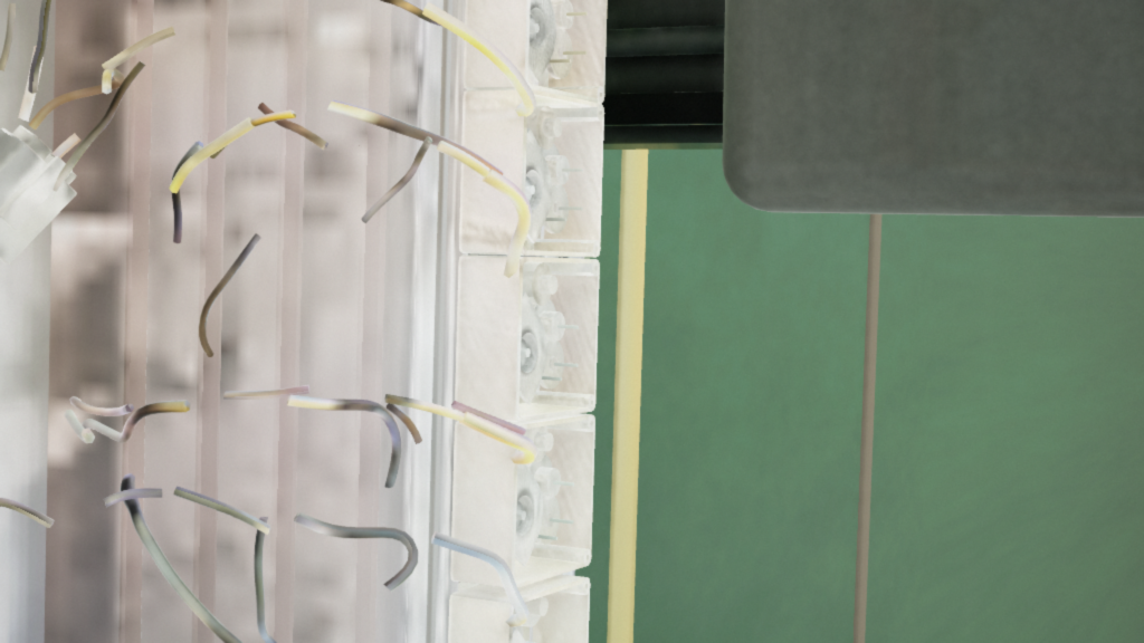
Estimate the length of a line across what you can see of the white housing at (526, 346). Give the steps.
Real size ≈ 5.0 cm
Edge pixels: (524, 420), (529, 256)
Apparent size = √((529 - 524)² + (420 - 256)²) = 164 px
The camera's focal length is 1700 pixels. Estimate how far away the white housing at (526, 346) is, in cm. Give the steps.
Depth = focal length · real size / apparent size = 1700 · 5.0 / 164 = 51.8 cm
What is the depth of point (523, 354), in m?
0.523
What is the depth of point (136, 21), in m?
0.544
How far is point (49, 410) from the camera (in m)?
0.562
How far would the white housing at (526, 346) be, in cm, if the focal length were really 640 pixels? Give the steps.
Depth = focal length · real size / apparent size = 640 · 5.0 / 164 = 19.5 cm
